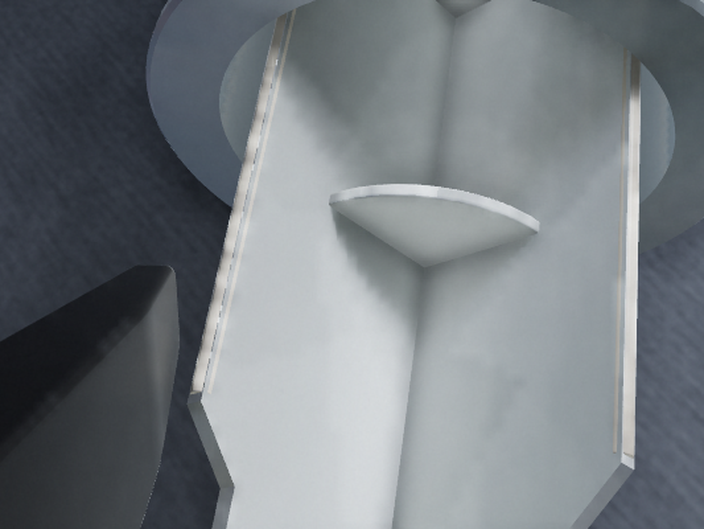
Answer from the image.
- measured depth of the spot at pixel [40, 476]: 7.2 cm
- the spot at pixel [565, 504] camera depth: 10.3 cm
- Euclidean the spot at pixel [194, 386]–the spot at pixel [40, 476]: 3.3 cm
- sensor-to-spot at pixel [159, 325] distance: 9.9 cm
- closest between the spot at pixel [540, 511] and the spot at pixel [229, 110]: the spot at pixel [540, 511]
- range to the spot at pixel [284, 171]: 11.9 cm
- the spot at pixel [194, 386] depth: 10.4 cm
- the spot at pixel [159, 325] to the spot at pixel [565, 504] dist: 4.5 cm
